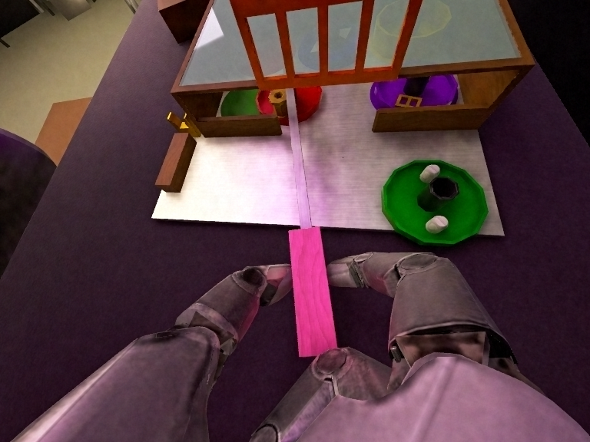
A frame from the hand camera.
> Work out how much farther the spot at pixel column 550, row 210 lies from the camera than the spot at pixel column 377, row 367 does. (Unit: mm) Format: JSON
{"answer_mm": 96}
> is the camera less than 70 mm away from the pink block @ column 306, row 285
Format: JSON
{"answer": false}
> How far is the spot at pixel column 554, row 324 from me, looking through this camera? (Unit: mm) Format: JSON
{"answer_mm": 133}
